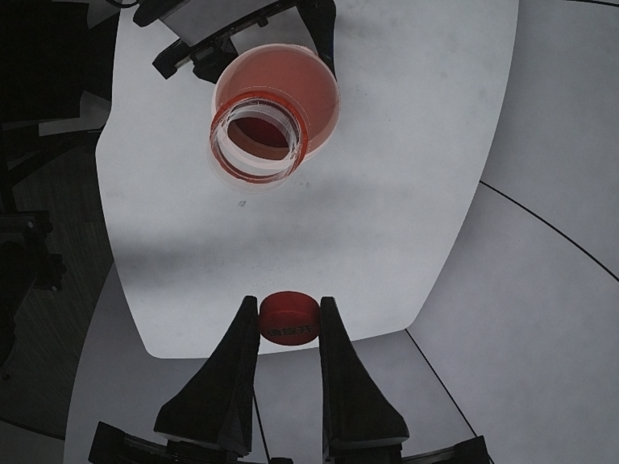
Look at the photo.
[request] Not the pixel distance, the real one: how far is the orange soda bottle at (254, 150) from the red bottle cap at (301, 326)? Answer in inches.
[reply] Somewhere around 3.8 in.
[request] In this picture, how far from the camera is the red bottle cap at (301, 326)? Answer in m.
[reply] 0.117 m from the camera.
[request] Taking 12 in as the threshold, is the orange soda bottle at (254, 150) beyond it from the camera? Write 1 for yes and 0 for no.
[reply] 0
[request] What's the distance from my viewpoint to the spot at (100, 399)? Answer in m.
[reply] Around 0.344 m.
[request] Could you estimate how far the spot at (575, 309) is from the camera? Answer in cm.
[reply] It's 26.3 cm away.
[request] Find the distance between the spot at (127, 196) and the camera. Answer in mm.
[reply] Close to 274 mm.
